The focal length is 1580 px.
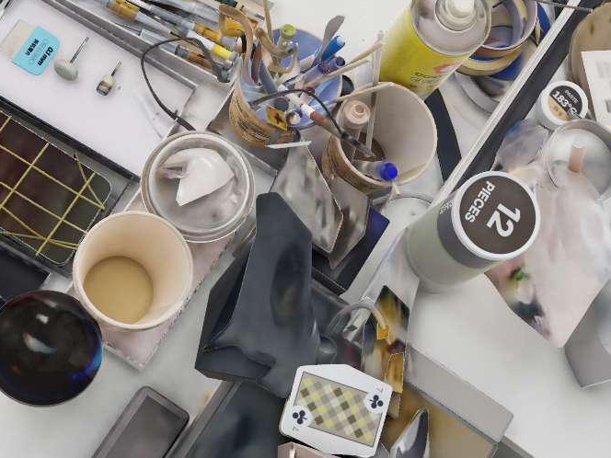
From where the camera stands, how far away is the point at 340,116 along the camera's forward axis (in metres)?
1.270

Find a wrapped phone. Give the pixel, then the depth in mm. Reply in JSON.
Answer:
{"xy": [46, 222], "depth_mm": 1300}

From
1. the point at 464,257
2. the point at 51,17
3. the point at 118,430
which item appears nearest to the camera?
the point at 464,257

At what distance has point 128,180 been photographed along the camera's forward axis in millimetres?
1335

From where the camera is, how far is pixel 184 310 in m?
1.325

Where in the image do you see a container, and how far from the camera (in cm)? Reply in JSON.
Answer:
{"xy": [171, 183], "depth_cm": 119.3}

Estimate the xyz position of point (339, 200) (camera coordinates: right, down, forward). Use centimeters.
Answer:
(2.7, -2.2, 125.0)

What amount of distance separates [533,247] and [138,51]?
0.385m

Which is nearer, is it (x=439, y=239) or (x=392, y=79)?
(x=439, y=239)

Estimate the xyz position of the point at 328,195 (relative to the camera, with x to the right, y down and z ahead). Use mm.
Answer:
(18, -26, 1234)

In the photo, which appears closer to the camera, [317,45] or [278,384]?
[278,384]

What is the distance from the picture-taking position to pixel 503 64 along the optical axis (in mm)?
1402

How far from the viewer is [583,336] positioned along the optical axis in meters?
1.243

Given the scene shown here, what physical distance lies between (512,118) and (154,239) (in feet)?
1.039

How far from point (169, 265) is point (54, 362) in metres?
0.127

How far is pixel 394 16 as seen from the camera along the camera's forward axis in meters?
1.421

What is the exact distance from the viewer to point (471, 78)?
1.416 meters

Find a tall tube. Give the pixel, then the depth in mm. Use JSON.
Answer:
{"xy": [455, 247], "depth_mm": 1140}

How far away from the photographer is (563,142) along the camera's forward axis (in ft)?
4.091

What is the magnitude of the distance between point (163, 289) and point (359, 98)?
0.224 meters
